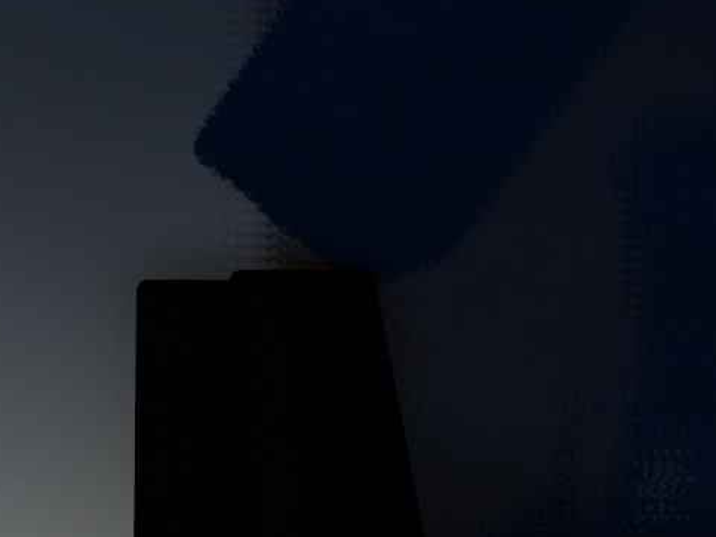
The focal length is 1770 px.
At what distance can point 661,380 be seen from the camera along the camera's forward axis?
8.7 cm

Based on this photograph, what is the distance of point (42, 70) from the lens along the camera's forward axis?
0.254ft

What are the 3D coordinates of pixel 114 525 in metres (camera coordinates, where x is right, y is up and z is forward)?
(-0.021, -0.023, 0.155)

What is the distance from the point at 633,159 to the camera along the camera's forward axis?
6.9cm

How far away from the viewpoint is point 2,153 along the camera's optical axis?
3.44 inches

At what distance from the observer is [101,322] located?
0.106 meters

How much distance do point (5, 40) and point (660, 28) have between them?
0.030 m

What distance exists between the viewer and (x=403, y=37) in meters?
0.066

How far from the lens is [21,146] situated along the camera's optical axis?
86 millimetres

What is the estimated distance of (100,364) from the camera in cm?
11.4

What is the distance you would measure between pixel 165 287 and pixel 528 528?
0.041 metres

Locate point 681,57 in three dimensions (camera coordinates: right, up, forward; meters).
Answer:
(0.011, 0.007, 0.062)

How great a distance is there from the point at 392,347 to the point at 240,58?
0.028 metres

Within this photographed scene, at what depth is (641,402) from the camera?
0.298ft

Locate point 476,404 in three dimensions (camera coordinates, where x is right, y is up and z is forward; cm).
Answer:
(0.6, -0.7, 9.8)
